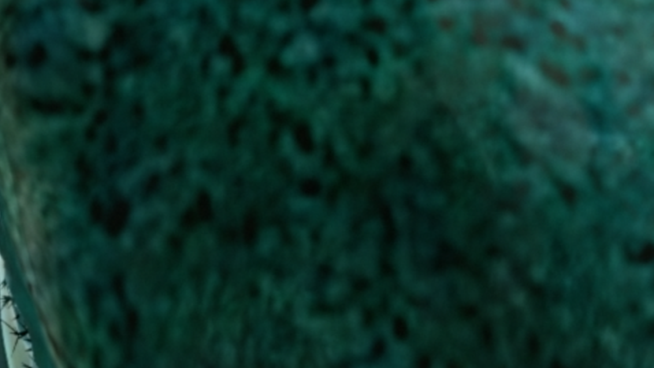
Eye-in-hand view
Looking through the camera, the spot at pixel [337, 8] is about 8.5 cm away.
Judging by eye, the spot at pixel [578, 114] is 8.5 cm from the camera.
The depth of the spot at pixel [251, 225] is 8.4 cm.
Along the camera's viewing axis, the spot at pixel [598, 123] is 8.6 cm out.
The spot at pixel [598, 123] and the spot at pixel [251, 225] sit about 1.9 cm from each other.
